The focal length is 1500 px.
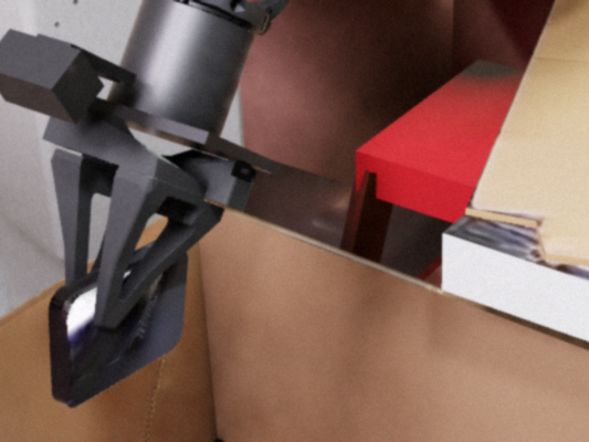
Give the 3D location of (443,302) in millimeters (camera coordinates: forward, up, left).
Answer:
(935, -51, -93)

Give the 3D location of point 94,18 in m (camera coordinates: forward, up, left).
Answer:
(1.118, 0.151, 0.149)

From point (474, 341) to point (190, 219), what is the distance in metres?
0.282

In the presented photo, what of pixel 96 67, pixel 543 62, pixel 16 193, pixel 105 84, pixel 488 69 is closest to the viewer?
pixel 96 67

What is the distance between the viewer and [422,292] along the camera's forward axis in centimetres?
94.3

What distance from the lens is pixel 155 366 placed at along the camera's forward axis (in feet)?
3.478

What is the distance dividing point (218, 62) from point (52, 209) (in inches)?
19.84

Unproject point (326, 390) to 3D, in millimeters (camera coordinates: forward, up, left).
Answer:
(1044, -118, -22)

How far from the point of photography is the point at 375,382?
1.009 m

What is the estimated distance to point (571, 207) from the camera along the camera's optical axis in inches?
33.76

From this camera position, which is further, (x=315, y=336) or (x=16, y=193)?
(x=16, y=193)

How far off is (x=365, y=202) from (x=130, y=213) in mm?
919

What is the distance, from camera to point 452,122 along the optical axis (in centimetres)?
162.4

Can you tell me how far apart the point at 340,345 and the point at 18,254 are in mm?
396

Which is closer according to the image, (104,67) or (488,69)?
(104,67)

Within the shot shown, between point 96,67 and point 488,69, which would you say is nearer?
point 96,67

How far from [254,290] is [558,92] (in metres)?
0.249

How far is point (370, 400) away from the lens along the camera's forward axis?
1.020 meters

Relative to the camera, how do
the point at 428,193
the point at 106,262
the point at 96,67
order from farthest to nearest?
the point at 428,193 > the point at 106,262 > the point at 96,67

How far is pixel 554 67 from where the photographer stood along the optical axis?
1.011 m

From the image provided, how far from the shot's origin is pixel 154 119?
681 millimetres

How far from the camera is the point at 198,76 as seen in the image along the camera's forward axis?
693 millimetres

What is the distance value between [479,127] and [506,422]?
27.70 inches
